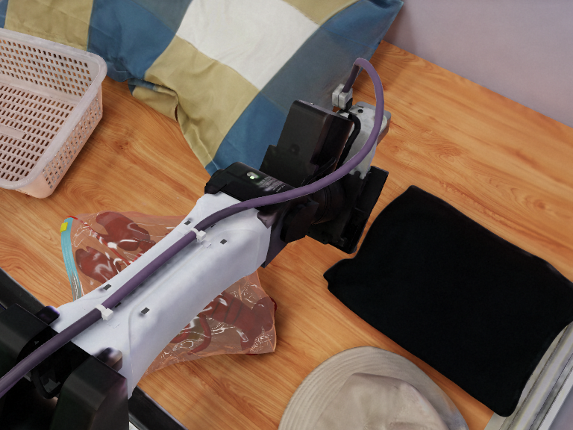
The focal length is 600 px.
Quick one: depth of the surface at (147, 197) in millimetres?
949 mm
Compute the depth of the black folded cloth at pixel (442, 292) in camera coordinates. Give it in millimetres.
828 mm
What's the distance to the surface at (305, 228) from the camera position in millimetres?
540 mm
